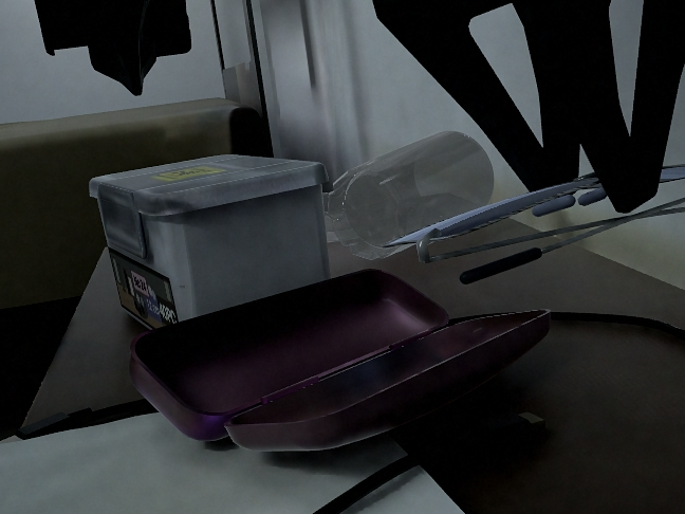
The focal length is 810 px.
* **farther target (the blue tinted glasses at (x=541, y=197), the purple glasses case at (x=378, y=377)):** The purple glasses case.
* **the surface at (x=38, y=425) depth:** 12.6 inches.
* **straight-line distance the blue tinted glasses at (x=541, y=197) to the surface at (x=243, y=467):** 5.0 inches.
